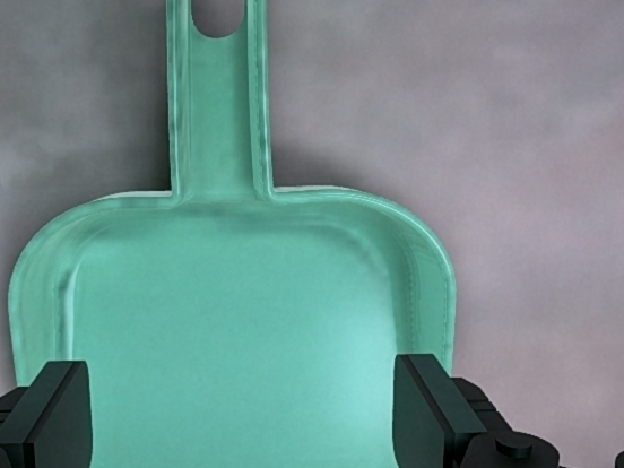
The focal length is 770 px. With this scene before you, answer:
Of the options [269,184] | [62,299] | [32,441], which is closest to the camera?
[32,441]

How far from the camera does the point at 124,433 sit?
0.27 m

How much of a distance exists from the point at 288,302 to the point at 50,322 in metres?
0.08

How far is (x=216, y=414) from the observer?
270mm

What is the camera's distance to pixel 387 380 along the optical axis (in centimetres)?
27.2

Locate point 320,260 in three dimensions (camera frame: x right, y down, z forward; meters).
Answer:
(0.003, 0.009, 0.262)

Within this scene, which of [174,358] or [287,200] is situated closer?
[287,200]

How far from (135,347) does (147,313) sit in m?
0.01

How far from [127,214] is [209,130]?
4.4cm

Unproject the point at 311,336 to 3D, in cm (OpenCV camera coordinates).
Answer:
(0.0, 3.5, 26.7)

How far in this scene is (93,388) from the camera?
0.26m

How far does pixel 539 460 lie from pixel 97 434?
0.20 metres

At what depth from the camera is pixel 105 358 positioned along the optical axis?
0.26m

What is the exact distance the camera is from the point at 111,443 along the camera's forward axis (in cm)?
26.9

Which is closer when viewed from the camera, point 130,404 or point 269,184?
point 269,184

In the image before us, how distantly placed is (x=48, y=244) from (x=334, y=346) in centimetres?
10.2

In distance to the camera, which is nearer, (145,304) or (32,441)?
(32,441)

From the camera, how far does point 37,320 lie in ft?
0.81

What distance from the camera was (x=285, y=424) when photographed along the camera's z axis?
0.894 ft

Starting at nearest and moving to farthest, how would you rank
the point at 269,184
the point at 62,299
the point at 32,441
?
the point at 32,441
the point at 269,184
the point at 62,299

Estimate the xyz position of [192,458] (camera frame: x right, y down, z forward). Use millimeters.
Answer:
(-42, 80, 272)

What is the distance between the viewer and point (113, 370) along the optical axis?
0.864 feet
